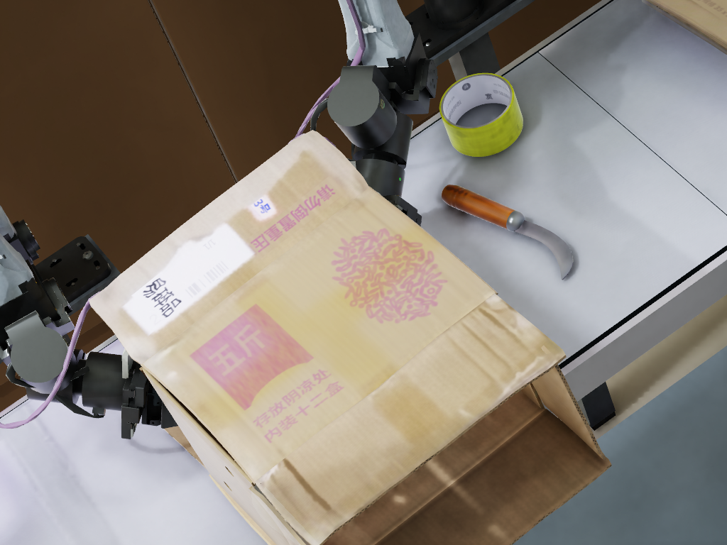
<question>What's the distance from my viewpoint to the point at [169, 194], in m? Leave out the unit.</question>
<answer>3.61</answer>
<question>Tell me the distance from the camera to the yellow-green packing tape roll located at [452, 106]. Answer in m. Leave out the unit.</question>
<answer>2.72</answer>
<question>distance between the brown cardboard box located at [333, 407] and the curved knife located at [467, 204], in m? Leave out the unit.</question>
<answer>0.44</answer>
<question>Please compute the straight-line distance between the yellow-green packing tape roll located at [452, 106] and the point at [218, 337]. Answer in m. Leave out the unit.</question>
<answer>0.50</answer>
